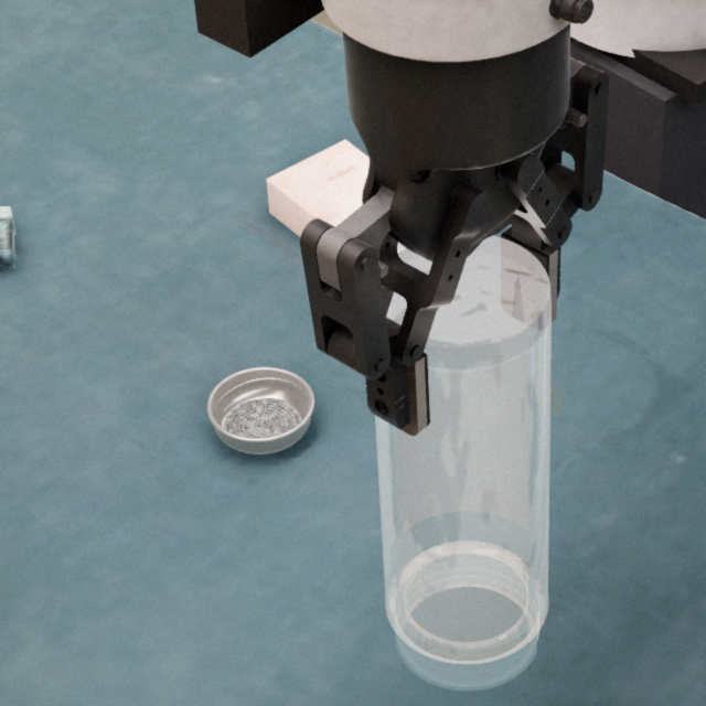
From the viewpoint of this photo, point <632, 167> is 1.318 meters away.
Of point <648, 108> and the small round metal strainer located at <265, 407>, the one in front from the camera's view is the small round metal strainer located at <265, 407>.
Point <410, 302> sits 0.777 meters from the camera.
